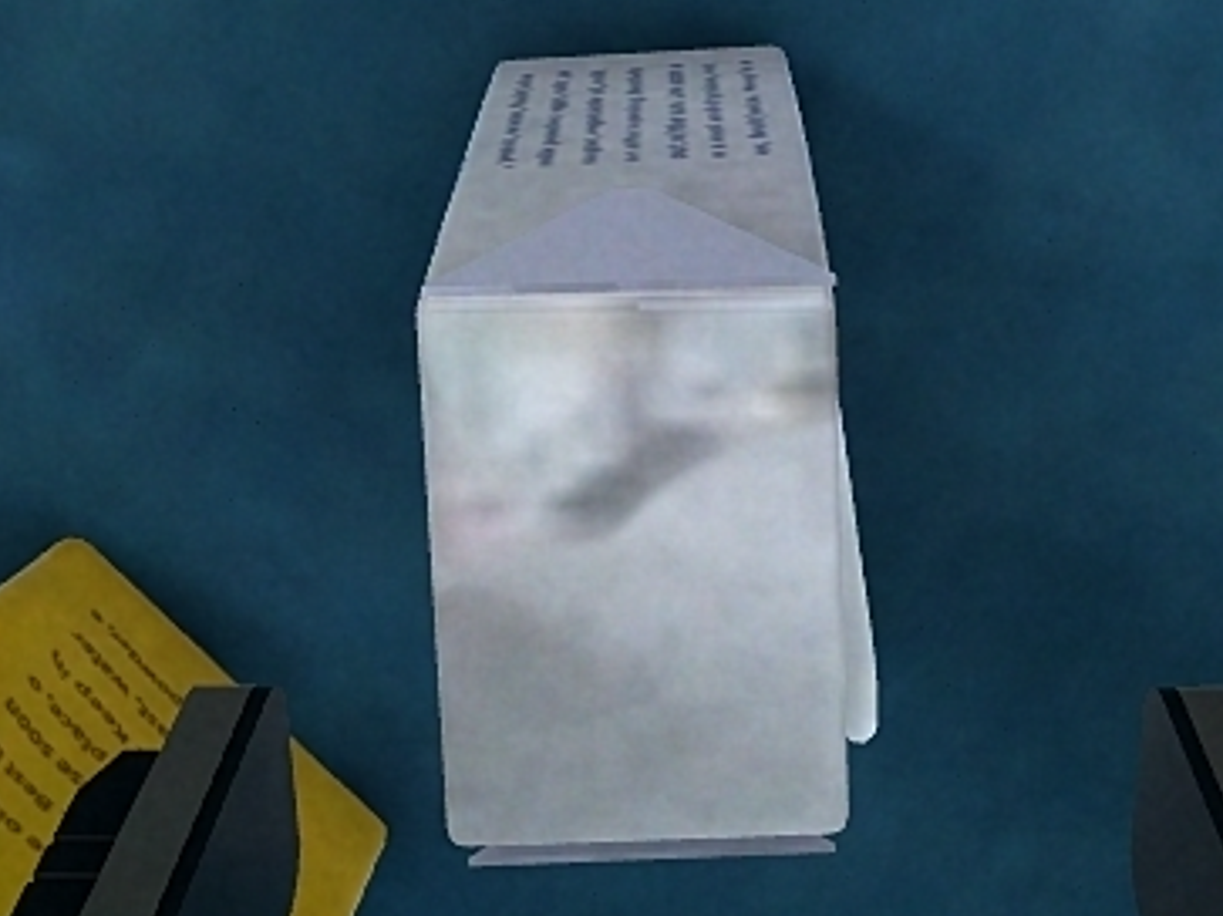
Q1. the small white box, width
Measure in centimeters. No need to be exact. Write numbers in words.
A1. four centimetres

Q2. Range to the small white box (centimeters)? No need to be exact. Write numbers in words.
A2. eighteen centimetres

